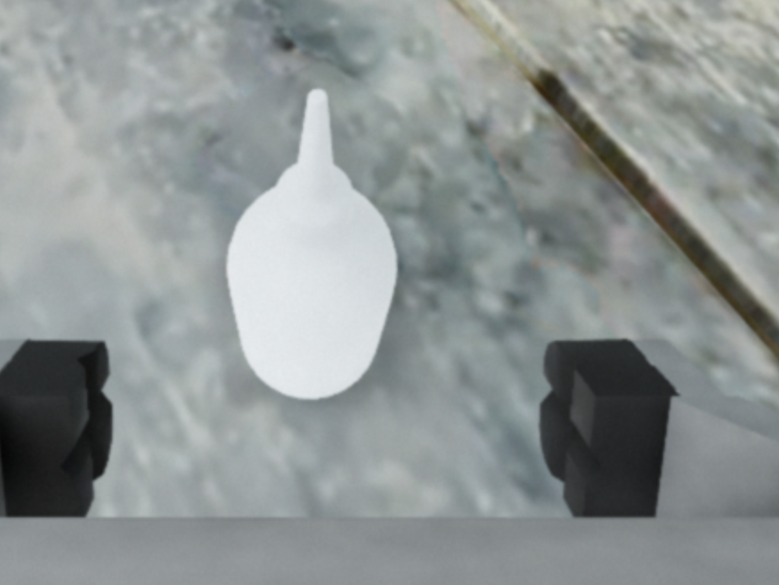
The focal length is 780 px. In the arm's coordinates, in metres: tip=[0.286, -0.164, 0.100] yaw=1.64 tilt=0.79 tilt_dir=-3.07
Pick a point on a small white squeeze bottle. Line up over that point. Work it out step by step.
Small white squeeze bottle: pixel (300, 345)
Going straight down, the gripper lands at: (316, 470)
Error right in the picture ≈ -0.004 m
Error up in the picture ≈ 0.013 m
Picture right, in the arm's axes = (cos(yaw), sin(yaw)) = (cos(1.64), sin(1.64)) = (-0.069, 0.998)
Picture up, in the arm's axes = (-sin(yaw), cos(yaw)) = (-0.998, -0.069)
Move = error right · picture right + error up · picture up = -0.004 · (-0.069, 0.998) + 0.013 · (-0.998, -0.069) = (-0.013, -0.005) m
Target = tip + move = (0.286, -0.164) + (-0.013, -0.005) = (0.273, -0.169) m
Length of the move = √((-0.013)² + (-0.005)²) = 0.014 m
Lined up already (within 0.02 m)? 0.014 < 0.02, so yes
